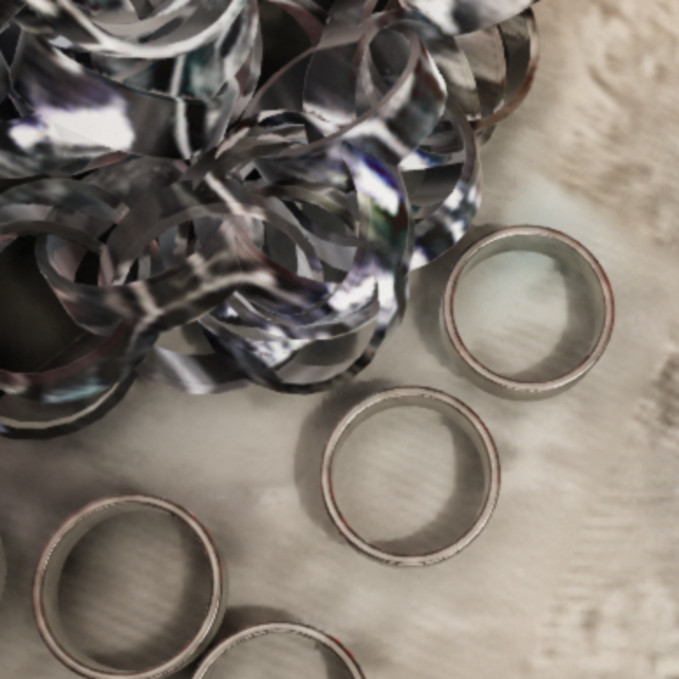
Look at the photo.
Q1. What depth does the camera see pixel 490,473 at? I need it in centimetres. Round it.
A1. 25 cm.

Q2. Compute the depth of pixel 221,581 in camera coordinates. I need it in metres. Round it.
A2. 0.25 m.

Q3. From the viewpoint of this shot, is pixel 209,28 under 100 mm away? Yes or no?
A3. No.

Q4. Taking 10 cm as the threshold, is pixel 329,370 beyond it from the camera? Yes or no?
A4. Yes.

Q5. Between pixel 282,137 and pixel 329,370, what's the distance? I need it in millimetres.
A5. 50 mm.

